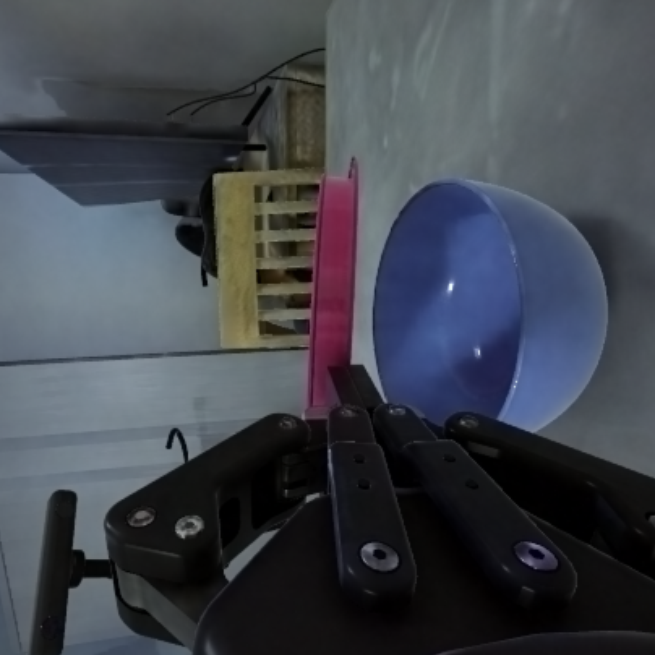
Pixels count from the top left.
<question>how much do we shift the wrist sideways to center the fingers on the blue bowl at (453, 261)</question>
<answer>9.3 cm to the right</answer>
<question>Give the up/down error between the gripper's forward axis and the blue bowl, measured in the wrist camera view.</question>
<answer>2.7 cm up</answer>
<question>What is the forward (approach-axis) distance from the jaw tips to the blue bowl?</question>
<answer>14.0 cm</answer>
